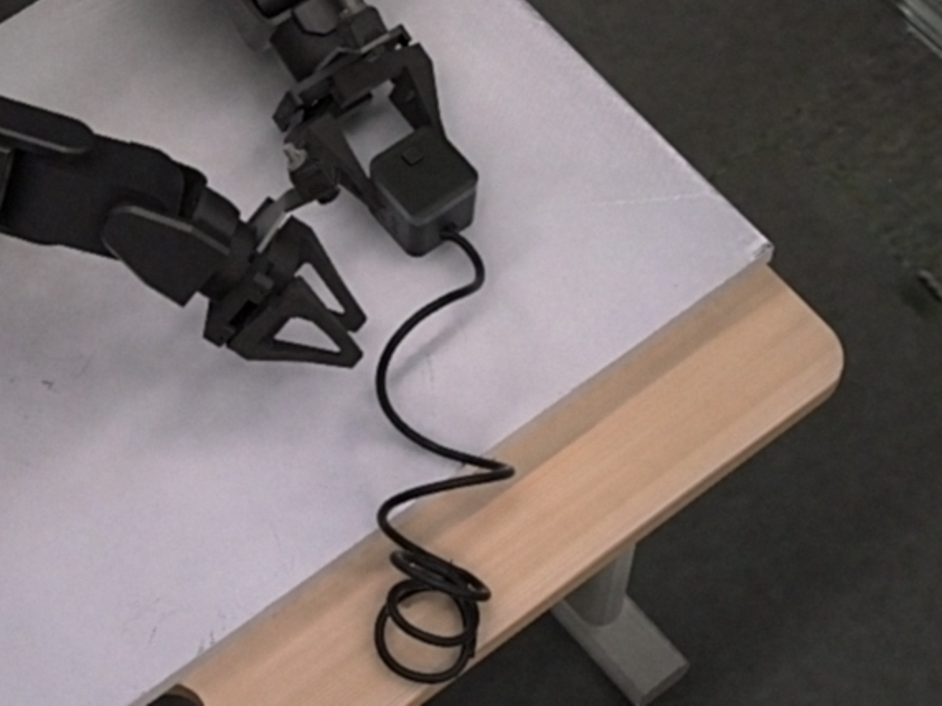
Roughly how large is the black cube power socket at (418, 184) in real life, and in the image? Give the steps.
Physical size ≈ 7.2 cm
Edges: (392, 145), (449, 230)
Apparent size = √((449 - 392)² + (230 - 145)²) = 102 px
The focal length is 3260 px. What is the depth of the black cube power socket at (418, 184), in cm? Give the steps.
Depth = focal length × physical size / apparent size = 3260 × 7.2 / 102 = 230.1 cm
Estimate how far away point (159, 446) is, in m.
2.22
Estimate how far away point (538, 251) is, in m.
2.31
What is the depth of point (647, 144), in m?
2.36
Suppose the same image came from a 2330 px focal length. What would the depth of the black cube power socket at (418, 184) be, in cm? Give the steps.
Depth = focal length × physical size / apparent size = 2330 × 7.2 / 102 = 164.5 cm
